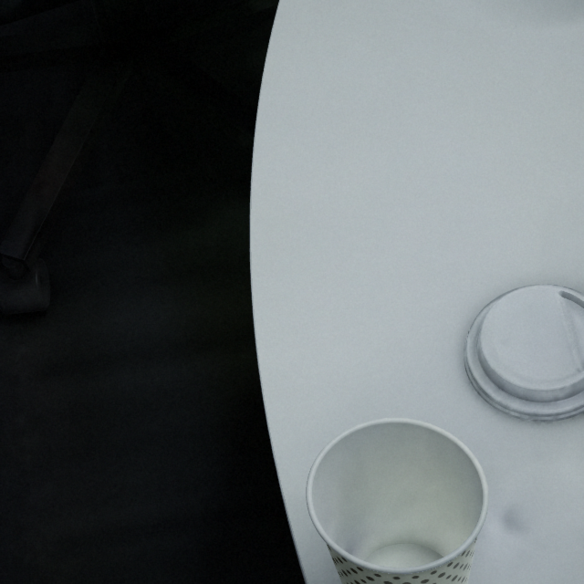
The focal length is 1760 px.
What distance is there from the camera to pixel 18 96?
86.66 inches

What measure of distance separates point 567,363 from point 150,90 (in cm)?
126.0

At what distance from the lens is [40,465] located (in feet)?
6.151

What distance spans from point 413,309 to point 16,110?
1224 mm

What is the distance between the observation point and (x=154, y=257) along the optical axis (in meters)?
2.026

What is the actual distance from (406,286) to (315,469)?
22.8 cm

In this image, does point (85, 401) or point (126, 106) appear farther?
point (126, 106)

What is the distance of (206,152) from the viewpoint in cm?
211.3

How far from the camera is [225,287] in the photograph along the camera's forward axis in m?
1.990

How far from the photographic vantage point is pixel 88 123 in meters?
1.999

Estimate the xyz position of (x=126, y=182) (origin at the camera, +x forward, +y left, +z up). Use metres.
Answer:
(2.098, 0.198, 0.130)

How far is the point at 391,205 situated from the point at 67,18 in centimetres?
125.3

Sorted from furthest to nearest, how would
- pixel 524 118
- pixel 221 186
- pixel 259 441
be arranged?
pixel 221 186, pixel 259 441, pixel 524 118

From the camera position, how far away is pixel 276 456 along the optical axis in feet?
3.311

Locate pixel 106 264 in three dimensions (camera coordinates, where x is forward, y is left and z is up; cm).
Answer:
(202.8, 21.4, 3.2)

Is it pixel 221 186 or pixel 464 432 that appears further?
pixel 221 186

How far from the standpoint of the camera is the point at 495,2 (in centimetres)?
120.6
